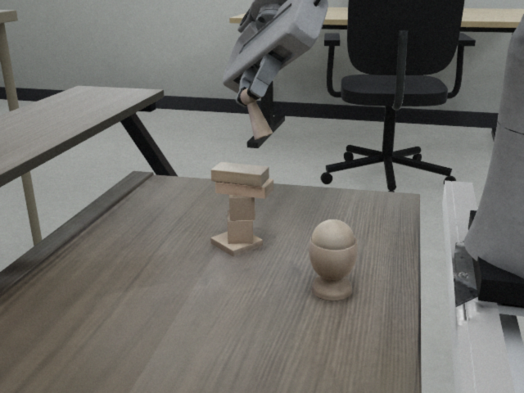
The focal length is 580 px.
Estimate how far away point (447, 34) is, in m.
2.406
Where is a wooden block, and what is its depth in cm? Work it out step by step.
Location: (231, 169)
Edge pixels: (211, 171), (269, 177)
Apparent size = √((269 − 211)² + (177 − 171)²) = 58 px
True size ≈ 6.7 cm
Distance = focal length × true size / apparent size = 580 × 6.7 / 58 = 67.0 cm
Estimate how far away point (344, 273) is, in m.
0.573
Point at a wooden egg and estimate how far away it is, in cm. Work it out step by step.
Location: (343, 236)
Edge pixels: (312, 234), (353, 234)
Apparent size = 353 − 312 = 41 px
True size ≈ 4.0 cm
Distance = focal length × true size / apparent size = 580 × 4.0 / 41 = 56.6 cm
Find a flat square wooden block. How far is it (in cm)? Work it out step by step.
Location: (221, 241)
Edge pixels: (211, 241), (256, 247)
Apparent size = √((256 − 211)² + (247 − 241)²) = 45 px
True size ≈ 5.6 cm
Distance = focal length × true size / apparent size = 580 × 5.6 / 45 = 72.2 cm
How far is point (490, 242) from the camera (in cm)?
59.3
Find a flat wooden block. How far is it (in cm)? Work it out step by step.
Location: (237, 191)
Edge pixels: (215, 191), (273, 188)
Apparent size = √((273 − 215)² + (191 − 188)²) = 58 px
True size ≈ 6.7 cm
Distance = focal length × true size / apparent size = 580 × 6.7 / 58 = 67.0 cm
